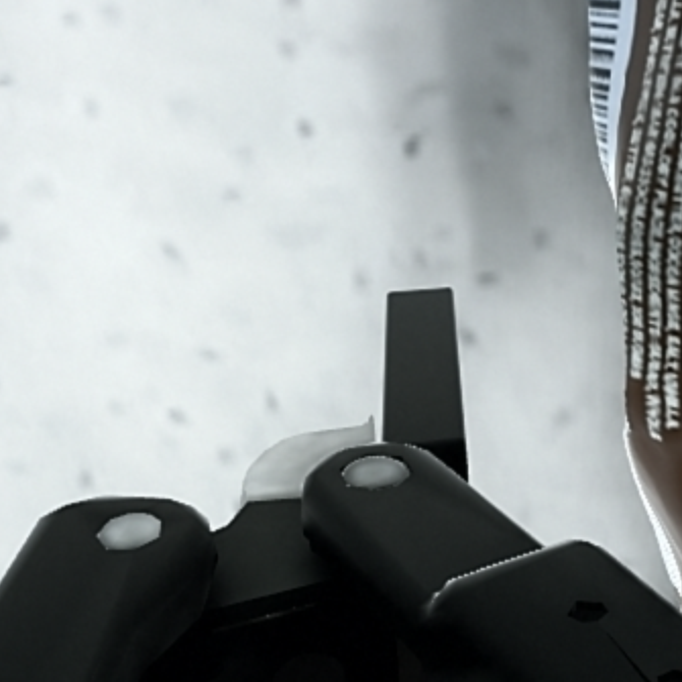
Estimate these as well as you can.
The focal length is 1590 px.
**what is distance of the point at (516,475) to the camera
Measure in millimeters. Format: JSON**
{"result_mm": 204}

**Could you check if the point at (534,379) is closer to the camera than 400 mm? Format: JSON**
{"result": true}

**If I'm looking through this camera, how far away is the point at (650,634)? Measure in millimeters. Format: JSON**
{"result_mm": 93}

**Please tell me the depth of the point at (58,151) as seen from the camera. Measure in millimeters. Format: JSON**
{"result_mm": 188}

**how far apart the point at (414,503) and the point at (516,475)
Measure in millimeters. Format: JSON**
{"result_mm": 88}

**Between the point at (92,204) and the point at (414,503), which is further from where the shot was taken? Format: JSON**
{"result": "point at (92,204)"}

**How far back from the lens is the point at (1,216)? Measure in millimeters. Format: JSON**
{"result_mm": 191}

